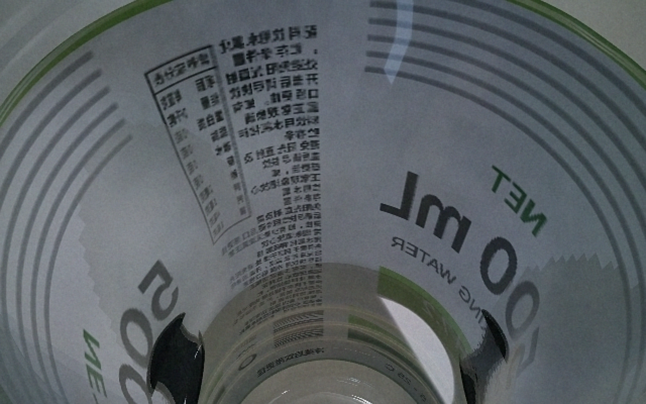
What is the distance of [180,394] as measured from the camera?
0.098 metres

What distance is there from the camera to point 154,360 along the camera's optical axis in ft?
0.278

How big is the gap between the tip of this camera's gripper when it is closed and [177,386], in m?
0.033

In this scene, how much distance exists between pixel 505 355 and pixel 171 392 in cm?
5.8

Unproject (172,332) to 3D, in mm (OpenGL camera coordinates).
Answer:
(-26, -23, -91)

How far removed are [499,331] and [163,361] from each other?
5.7 cm

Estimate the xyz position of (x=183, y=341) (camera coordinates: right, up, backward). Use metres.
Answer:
(-0.026, -0.026, -0.098)

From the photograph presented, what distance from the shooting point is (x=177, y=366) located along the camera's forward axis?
9.5cm

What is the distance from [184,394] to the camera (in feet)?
0.328

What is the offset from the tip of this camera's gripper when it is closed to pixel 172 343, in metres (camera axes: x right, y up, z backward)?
(-0.028, -0.001, 0.019)

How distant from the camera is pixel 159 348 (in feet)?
0.285

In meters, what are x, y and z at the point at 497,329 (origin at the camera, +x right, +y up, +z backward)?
(0.030, -0.022, -0.091)

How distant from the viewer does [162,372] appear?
0.087m

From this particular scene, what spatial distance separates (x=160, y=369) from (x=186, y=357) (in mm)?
15

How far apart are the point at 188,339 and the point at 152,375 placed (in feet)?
0.060

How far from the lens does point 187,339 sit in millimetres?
100

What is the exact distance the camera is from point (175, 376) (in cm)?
9.4

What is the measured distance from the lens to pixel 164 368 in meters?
0.088
